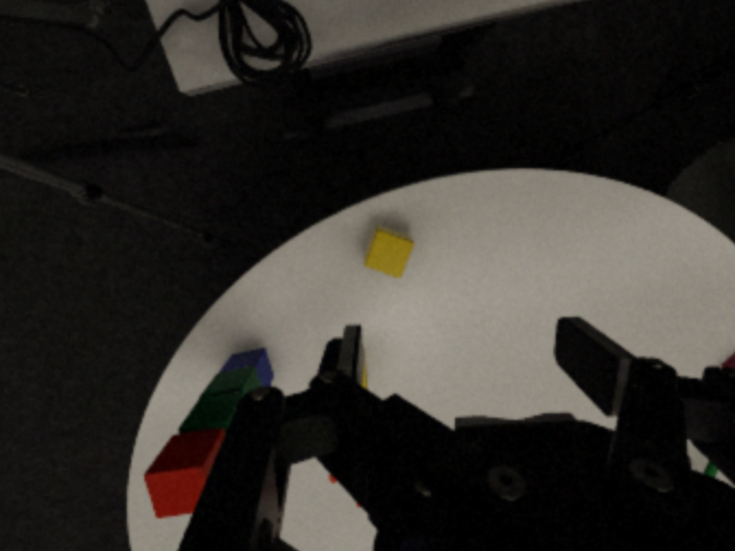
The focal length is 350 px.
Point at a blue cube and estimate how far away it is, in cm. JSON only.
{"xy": [243, 357], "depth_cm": 47.3}
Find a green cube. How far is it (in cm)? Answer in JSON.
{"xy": [241, 374], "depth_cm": 42.3}
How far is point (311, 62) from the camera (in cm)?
43.7
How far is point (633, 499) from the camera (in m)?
0.06
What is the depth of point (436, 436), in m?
0.08
